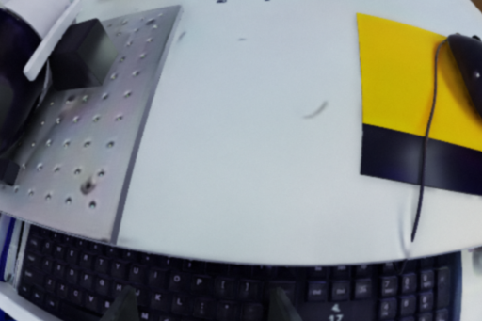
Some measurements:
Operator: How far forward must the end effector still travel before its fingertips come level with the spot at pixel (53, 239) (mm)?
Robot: About 81 mm.
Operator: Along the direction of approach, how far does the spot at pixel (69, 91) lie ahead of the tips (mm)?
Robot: About 87 mm.
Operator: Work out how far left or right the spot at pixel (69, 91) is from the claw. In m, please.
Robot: Left by 0.143 m.
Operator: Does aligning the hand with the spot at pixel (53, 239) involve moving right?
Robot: No.
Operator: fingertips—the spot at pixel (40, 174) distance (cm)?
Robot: About 17.1 cm.
